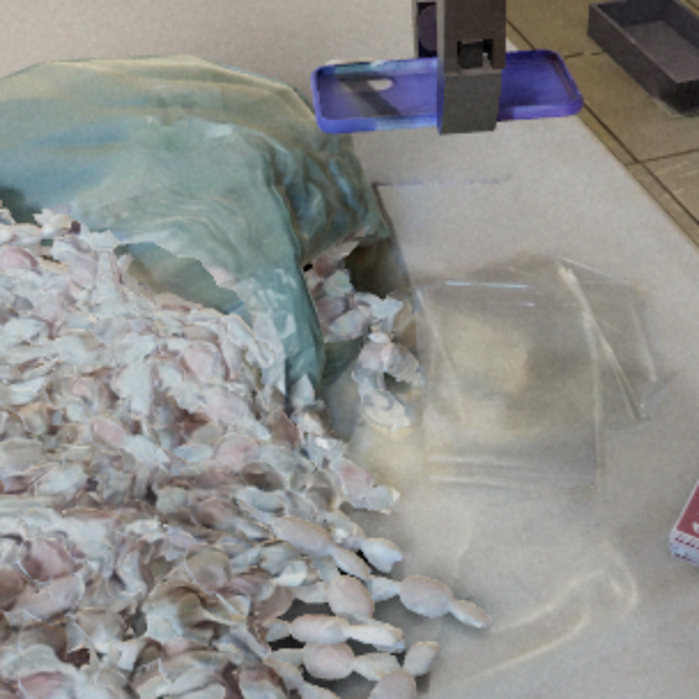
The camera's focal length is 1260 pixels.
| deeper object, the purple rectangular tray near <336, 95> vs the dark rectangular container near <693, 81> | dark rectangular container |
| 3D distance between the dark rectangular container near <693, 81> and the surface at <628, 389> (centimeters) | 194.6 |
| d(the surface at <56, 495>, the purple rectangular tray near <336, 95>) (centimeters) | 30.4 |
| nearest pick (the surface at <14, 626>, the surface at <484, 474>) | surface at <14, 626> |
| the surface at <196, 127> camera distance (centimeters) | 89.0 |
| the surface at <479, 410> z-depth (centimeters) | 80.8 |
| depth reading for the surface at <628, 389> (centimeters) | 82.0 |
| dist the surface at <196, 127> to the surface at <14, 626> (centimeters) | 38.8 |
